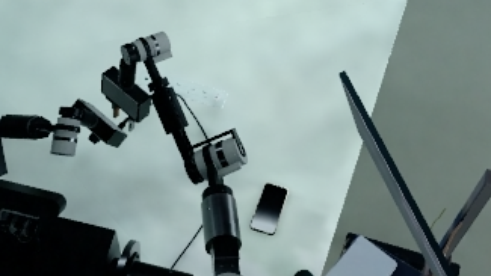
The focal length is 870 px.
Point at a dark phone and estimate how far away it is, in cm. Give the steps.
Position in the image: (260, 219)
Endpoints: (261, 231), (276, 185)
Size in pixels = sqrt((276 - 261)^2 + (231 - 185)^2) = 48 px
True size ≈ 14.6 cm
Depth = focal length * true size / size in pixels = 870 * 14.6 / 48 = 264.6 cm
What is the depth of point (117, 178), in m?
2.500
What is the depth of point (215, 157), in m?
2.160
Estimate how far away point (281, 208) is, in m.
2.488
